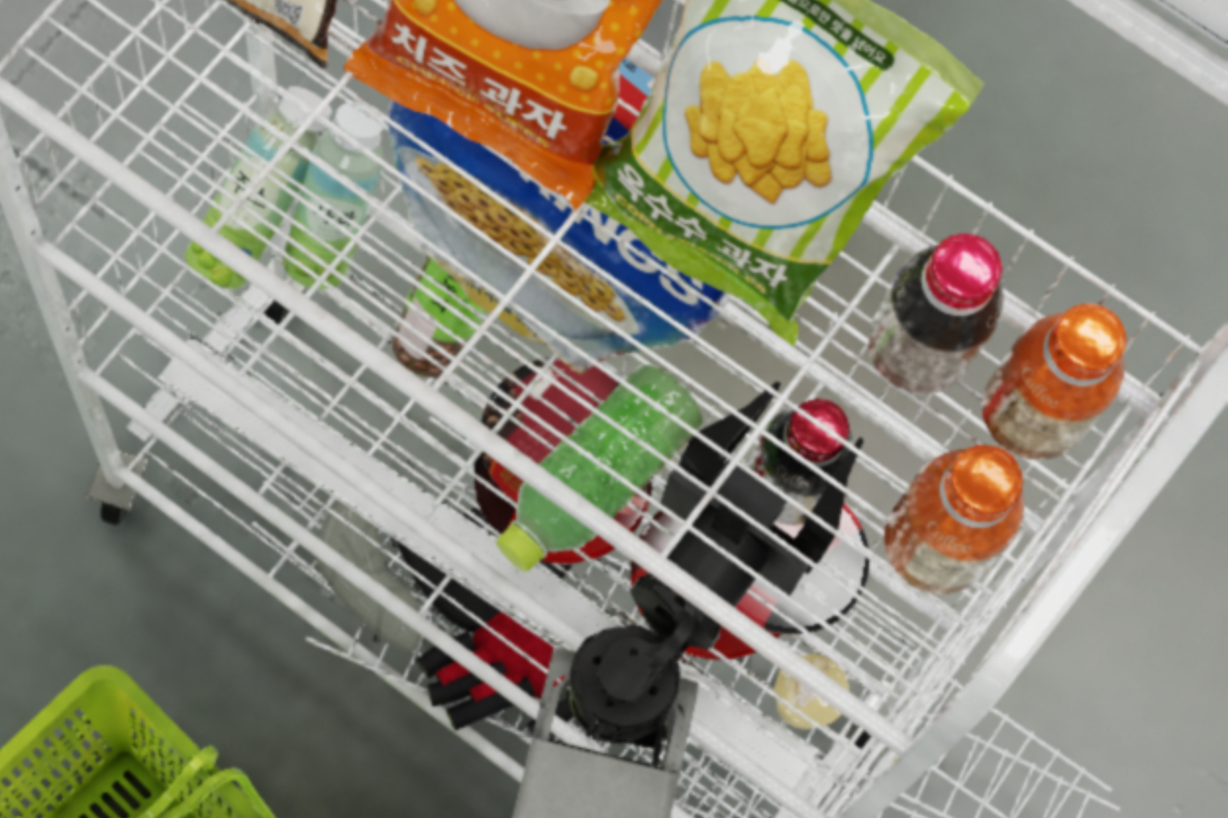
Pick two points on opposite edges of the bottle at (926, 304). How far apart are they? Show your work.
Actual size ≈ 6.1 cm
Edge pixels: (890, 284), (988, 340)
Size in pixels = √((988 − 890)² + (340 − 284)²) = 113 px
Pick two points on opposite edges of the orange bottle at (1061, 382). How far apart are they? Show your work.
Actual size ≈ 6.0 cm
Edge pixels: (1014, 342), (1100, 416)
Size in pixels = √((1100 − 1014)² + (416 − 342)²) = 113 px
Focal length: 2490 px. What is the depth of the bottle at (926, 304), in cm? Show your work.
Depth = focal length × actual size ÷ size in pixels = 2490 × 6.1 ÷ 113 = 134.4 cm
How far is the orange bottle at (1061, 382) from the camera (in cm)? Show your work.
Depth = focal length × actual size ÷ size in pixels = 2490 × 6.0 ÷ 113 = 132.2 cm
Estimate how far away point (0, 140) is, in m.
1.576
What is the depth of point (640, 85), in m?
1.558
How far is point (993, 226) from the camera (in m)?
2.454
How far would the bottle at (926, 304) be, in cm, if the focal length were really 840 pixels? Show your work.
Depth = focal length × actual size ÷ size in pixels = 840 × 6.1 ÷ 113 = 45.3 cm
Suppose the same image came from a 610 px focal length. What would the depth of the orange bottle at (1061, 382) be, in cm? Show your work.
Depth = focal length × actual size ÷ size in pixels = 610 × 6.0 ÷ 113 = 32.4 cm
